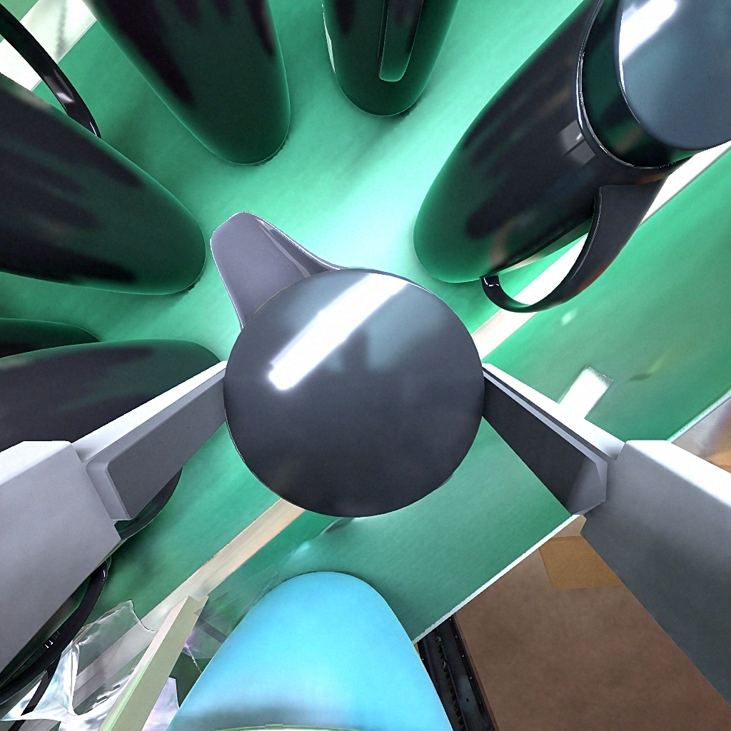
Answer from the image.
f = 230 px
Checking: how far is the kettle at (96, 585) from my camera right now in cm?
25.0 centimeters
What's the camera's distance to the long bar at (153, 664) in cm?
28.0 centimeters
More than 59 centimeters between the camera and the white rectangle at (580, 390)? Reply YES or NO.
NO
The long bar at (153, 664) from pixel (603, 138), distance in cm?
60.8 centimeters
